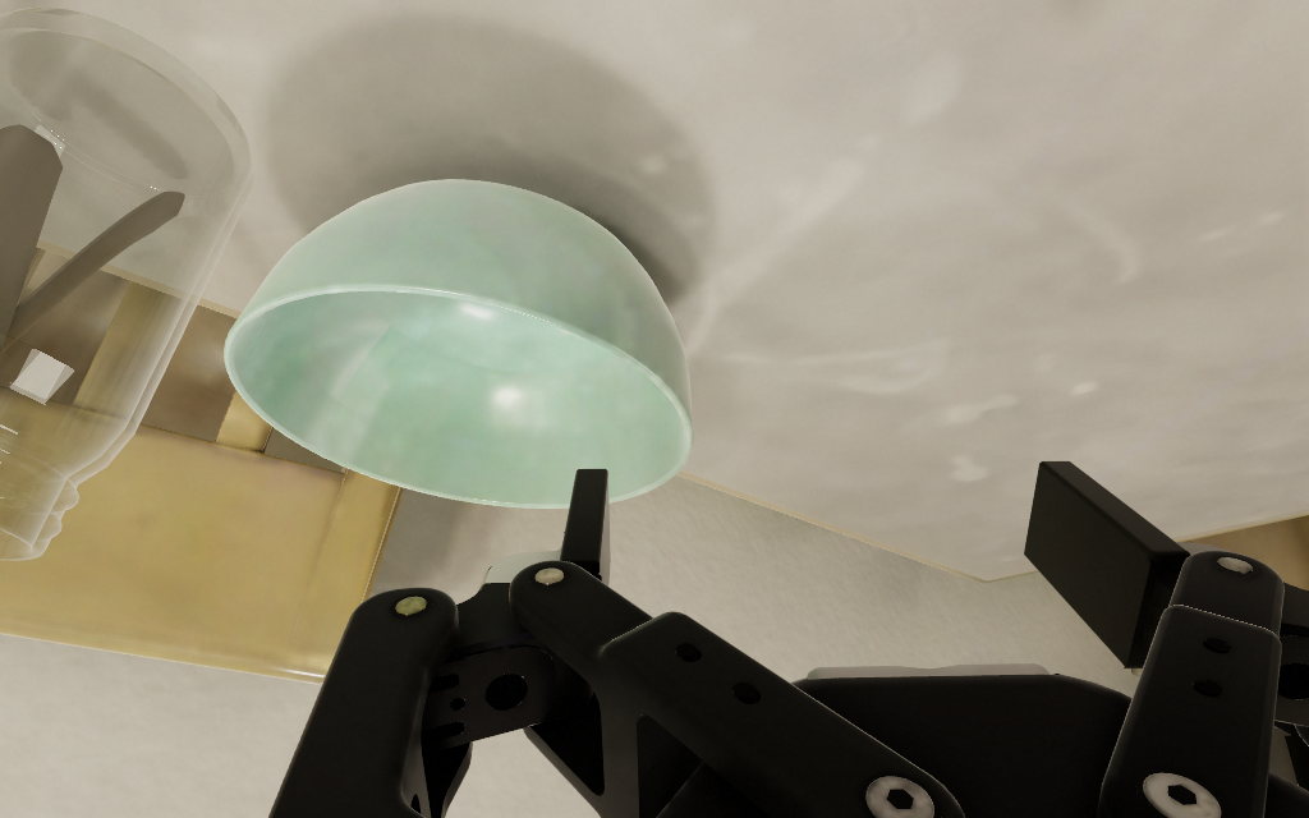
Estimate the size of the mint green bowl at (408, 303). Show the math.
Physical span ~ 12.0 cm
Edges: (253, 296), (690, 384)
Span in pixels = sqrt((690 - 253)**2 + (384 - 296)**2) = 446 px
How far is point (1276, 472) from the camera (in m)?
0.375
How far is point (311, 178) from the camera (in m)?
0.263
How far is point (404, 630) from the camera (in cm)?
9.9
